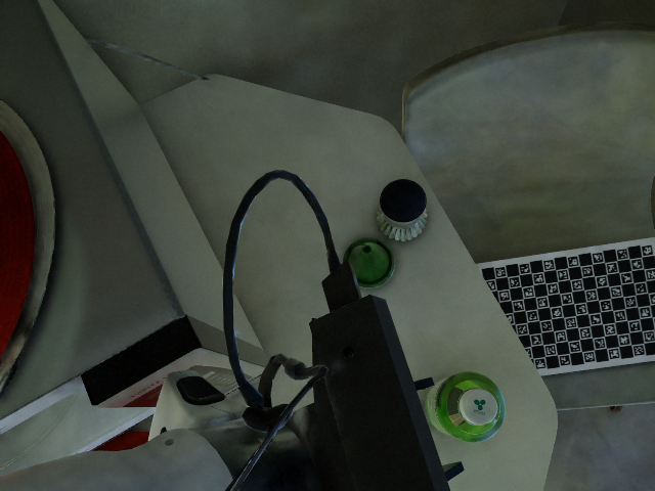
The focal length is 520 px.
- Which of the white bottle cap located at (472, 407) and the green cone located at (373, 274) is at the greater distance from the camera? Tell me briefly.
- Probably the green cone.
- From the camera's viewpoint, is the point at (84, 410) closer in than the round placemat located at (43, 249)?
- No
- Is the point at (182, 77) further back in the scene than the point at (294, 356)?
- Yes
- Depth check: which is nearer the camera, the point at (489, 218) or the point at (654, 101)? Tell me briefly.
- The point at (654, 101) is closest.
